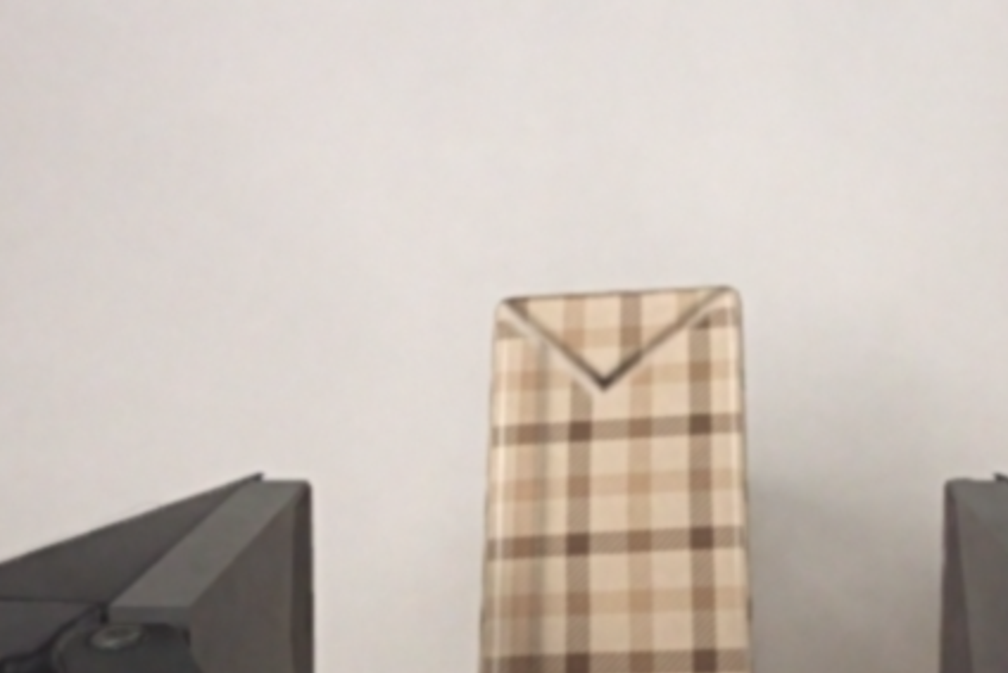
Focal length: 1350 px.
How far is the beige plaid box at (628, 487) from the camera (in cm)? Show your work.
True size ~ 3.1 cm
Edge pixels: (485, 487), (748, 487)
Size in the image = 748 - 485 = 263 px
Distance = focal length * true size / size in the image = 1350 * 3.1 / 263 = 15.9 cm
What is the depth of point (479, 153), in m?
0.29
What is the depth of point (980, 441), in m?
0.27
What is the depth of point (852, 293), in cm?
28.2
